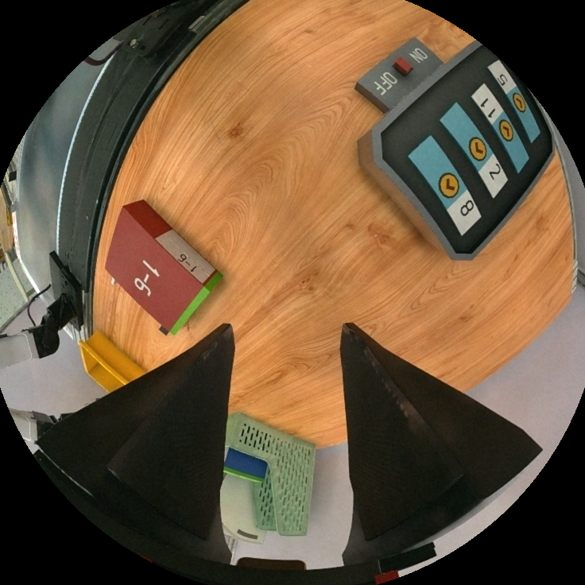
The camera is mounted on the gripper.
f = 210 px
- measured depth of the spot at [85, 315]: 34.6 cm.
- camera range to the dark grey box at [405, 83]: 9.4 cm.
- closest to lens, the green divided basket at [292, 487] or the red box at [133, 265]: The red box.
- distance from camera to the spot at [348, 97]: 12.4 cm.
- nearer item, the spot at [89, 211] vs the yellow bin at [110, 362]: The spot at [89, 211].
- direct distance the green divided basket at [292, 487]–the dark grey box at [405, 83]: 69.2 cm.
